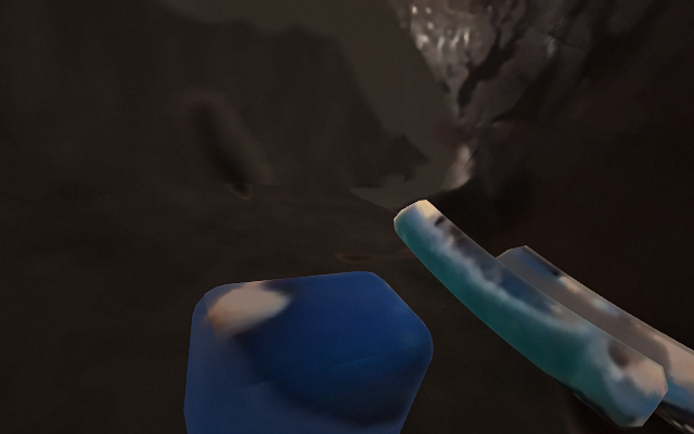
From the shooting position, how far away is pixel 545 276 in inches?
6.65

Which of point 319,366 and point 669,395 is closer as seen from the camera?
point 319,366

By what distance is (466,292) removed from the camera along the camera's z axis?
0.163m

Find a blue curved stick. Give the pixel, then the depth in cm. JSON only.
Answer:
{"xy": [625, 378], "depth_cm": 12.2}

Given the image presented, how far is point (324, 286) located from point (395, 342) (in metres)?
0.021

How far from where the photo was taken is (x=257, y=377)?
6.4 cm

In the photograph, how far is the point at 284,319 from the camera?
0.076 metres

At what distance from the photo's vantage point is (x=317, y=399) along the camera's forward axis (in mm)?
70

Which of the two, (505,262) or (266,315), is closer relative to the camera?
(266,315)

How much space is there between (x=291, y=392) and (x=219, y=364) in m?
0.013

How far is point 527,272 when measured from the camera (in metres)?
0.173

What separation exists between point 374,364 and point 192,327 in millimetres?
38

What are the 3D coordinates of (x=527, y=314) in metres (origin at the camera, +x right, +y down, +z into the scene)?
(0.070, 0.038, 0.146)

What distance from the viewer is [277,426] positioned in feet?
0.221

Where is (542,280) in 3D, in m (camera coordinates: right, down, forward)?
(0.087, 0.028, 0.168)

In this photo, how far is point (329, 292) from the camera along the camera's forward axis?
0.288ft

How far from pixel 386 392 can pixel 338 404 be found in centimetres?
1.2

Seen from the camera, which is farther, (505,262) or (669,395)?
(505,262)
